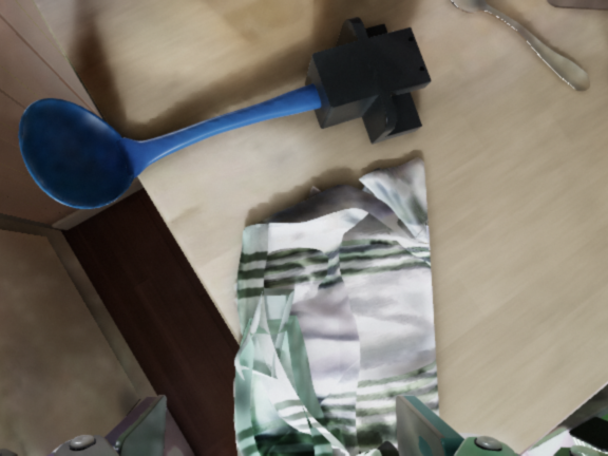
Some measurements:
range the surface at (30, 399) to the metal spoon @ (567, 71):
92.6 centimeters
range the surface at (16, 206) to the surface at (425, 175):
97.6 centimeters
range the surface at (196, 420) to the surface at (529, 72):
122.8 centimeters
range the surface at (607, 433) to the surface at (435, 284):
25.2 centimeters
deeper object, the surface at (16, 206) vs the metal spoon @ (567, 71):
The surface at (16, 206)
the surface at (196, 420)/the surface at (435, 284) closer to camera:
The surface at (435, 284)
